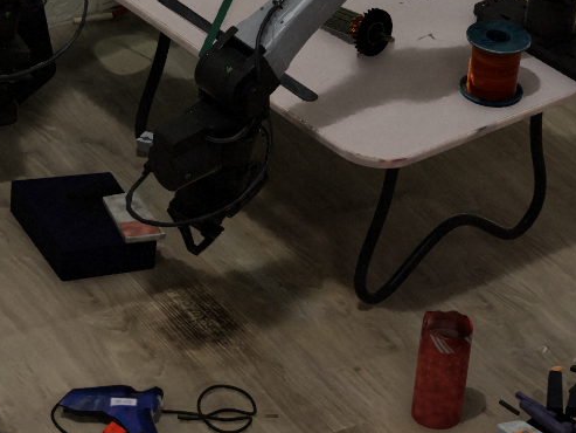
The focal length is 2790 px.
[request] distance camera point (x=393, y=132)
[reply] About 3.24 m
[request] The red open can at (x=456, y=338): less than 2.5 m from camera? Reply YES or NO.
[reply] NO
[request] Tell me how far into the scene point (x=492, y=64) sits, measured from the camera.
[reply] About 3.29 m
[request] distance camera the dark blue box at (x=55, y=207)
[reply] About 3.43 m
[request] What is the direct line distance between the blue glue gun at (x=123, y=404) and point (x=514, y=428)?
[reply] About 0.44 m
